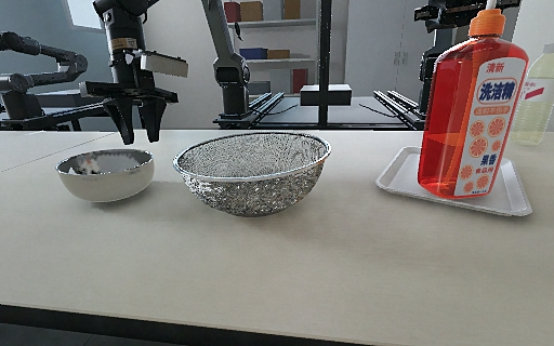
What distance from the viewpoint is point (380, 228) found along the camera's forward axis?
345mm

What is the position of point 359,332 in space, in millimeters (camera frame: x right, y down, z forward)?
(63, 121, 214)

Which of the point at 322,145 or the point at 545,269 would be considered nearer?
the point at 545,269

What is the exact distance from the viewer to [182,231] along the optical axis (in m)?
0.350

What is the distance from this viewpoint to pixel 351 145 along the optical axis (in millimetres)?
689

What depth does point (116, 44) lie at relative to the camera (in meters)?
0.449

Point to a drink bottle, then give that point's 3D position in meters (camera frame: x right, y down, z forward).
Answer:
(536,120), at (0.576, -0.117, 0.625)

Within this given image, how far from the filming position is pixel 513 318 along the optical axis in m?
0.222

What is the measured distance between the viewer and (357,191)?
444 millimetres

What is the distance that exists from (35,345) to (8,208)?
0.985 m

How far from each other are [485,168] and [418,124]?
1.522 feet

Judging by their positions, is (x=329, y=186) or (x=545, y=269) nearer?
(x=545, y=269)

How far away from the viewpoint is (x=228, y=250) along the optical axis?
1.028 ft

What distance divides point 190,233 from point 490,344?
0.302 metres

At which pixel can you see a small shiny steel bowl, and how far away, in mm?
[77,172], 460 mm

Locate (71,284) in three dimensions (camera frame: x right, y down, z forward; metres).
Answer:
(-0.197, 0.107, 0.270)

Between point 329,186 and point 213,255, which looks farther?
point 329,186

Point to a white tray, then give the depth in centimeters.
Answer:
[503,194], 41.6 centimeters

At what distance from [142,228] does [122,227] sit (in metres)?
0.027

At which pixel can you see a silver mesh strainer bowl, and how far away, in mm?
(324, 150), 407 mm

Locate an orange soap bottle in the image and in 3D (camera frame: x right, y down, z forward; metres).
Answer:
(472, 66), at (0.232, -0.127, 0.335)

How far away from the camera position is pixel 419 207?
0.393 metres
